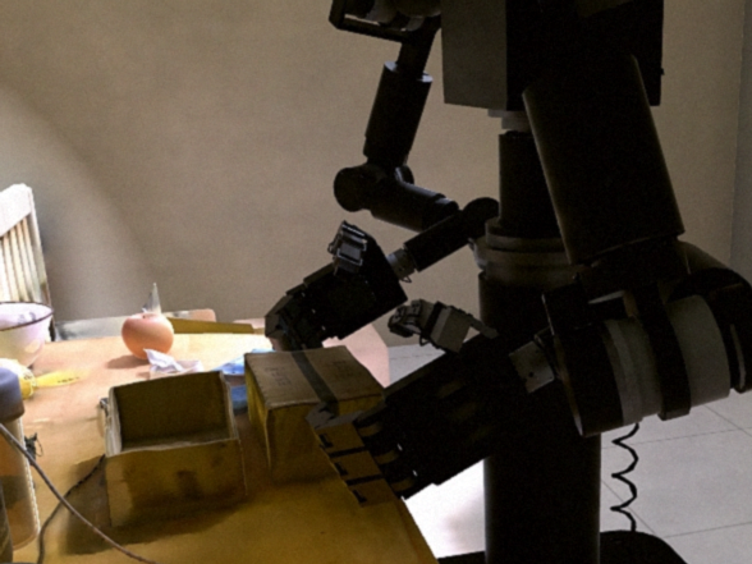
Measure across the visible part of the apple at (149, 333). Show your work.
Actual size ~ 7.5 cm
Endpoints: (124, 341), (172, 327)
Apparent size = sqrt((172 - 124)**2 + (341 - 327)**2) = 50 px
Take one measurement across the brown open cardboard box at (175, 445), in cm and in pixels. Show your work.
Actual size ~ 12.8 cm
Endpoints: (106, 457), (239, 435)
Apparent size = sqrt((239 - 106)**2 + (457 - 435)**2) = 135 px
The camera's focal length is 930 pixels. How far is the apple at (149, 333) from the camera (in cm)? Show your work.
Depth = focal length * actual size / apparent size = 930 * 7.5 / 50 = 139.5 cm
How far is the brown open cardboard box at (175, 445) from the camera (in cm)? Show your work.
Depth = focal length * actual size / apparent size = 930 * 12.8 / 135 = 88.2 cm
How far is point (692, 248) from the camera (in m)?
0.757
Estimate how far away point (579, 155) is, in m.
0.608
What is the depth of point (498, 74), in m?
0.962
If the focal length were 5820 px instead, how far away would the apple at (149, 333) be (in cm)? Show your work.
Depth = focal length * actual size / apparent size = 5820 * 7.5 / 50 = 873.0 cm
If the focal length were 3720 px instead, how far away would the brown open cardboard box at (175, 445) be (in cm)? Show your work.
Depth = focal length * actual size / apparent size = 3720 * 12.8 / 135 = 352.7 cm
